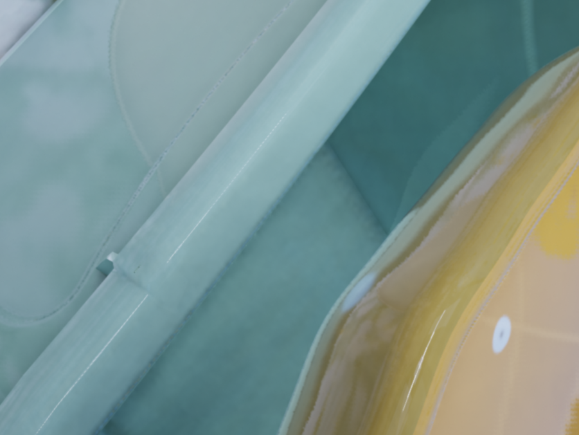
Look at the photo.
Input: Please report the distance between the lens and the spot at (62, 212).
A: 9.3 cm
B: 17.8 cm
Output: B
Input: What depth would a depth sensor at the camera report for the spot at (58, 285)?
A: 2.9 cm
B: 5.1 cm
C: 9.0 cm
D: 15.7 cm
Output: D
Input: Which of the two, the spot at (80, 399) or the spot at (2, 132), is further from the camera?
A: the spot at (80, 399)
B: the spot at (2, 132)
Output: B
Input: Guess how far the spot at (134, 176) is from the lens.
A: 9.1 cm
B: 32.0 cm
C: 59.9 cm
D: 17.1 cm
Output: D
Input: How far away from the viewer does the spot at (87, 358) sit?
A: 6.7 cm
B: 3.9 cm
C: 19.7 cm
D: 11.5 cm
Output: D
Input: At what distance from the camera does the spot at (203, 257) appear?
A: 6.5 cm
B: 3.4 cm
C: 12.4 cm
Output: C
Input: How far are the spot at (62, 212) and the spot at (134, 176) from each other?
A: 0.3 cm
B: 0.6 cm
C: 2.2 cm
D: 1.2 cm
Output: C
